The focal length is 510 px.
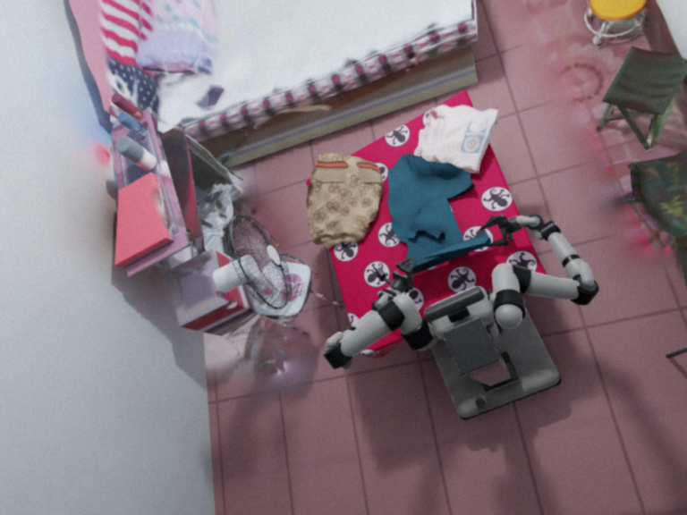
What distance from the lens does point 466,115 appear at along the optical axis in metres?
2.182

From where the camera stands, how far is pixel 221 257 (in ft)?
8.798

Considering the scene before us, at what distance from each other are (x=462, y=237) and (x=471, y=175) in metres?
0.305

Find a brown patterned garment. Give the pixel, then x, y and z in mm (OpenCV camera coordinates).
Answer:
(347, 217), at (18, -180, 2315)

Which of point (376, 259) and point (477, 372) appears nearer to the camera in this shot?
point (477, 372)

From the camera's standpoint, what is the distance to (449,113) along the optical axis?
7.253 feet

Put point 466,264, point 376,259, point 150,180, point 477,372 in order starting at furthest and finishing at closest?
point 150,180 > point 376,259 > point 466,264 > point 477,372

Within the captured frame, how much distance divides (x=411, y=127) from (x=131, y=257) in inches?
56.31

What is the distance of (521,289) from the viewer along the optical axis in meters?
1.664

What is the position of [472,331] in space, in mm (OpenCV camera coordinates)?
(347, 198, 1375)

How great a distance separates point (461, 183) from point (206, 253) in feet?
4.361

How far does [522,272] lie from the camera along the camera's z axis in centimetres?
166.3

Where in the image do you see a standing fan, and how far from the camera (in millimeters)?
(292,282), 2409 millimeters

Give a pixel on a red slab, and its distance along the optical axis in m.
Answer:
[148,211], 2.404 m

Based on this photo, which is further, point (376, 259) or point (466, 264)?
point (376, 259)

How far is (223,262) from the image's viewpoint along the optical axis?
105.37 inches

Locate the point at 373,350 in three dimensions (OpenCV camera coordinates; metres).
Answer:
(0.126, 0.390, 2.154)

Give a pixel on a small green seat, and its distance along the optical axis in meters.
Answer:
[659, 80], 2.308 meters

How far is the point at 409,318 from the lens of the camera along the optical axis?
1.618 metres

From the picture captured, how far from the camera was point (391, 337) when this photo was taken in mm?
2141

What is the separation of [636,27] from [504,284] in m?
1.887

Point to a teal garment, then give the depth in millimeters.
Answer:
(418, 210), 2223 millimeters
